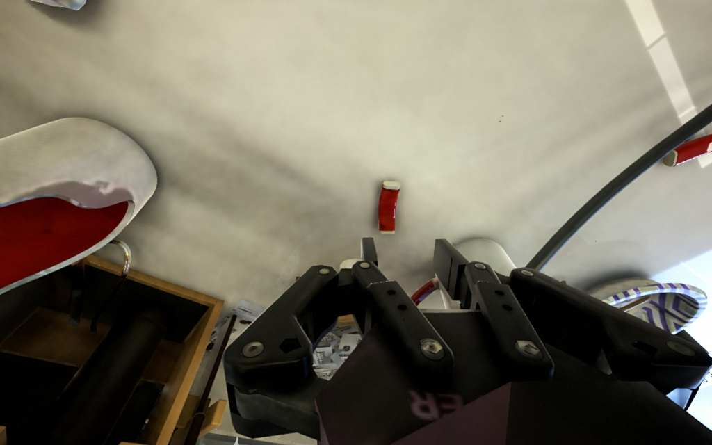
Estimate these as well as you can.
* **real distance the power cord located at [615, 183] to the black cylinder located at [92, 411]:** 448 millimeters
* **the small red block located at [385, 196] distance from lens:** 231 millimeters
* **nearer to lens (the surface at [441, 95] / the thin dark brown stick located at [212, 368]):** the surface at [441, 95]
